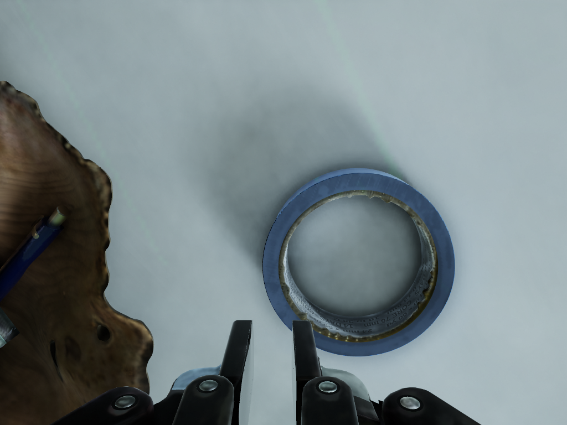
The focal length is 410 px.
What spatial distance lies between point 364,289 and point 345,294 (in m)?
0.011

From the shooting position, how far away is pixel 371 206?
0.222 m

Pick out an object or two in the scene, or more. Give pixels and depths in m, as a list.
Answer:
- blue tape roll (431, 224): 0.196 m
- blue pen (13, 264): 0.210 m

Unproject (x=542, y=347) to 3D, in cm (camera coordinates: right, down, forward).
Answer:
(14.5, 7.5, 22.9)

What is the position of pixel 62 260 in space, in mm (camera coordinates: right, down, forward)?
(-111, 24, 205)

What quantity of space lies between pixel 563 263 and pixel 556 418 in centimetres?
9.3

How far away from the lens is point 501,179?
0.214m

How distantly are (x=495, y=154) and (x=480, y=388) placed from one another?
134 mm

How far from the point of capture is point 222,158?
224 mm

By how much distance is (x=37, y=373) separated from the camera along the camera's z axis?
234 millimetres

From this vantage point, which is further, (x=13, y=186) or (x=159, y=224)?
(x=159, y=224)

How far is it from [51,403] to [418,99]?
26.1cm

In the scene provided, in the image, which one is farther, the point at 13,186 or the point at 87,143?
the point at 87,143

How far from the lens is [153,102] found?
0.221 m

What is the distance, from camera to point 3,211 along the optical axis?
8.16 inches

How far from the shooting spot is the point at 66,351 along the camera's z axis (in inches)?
8.17

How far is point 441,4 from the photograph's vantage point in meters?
0.201
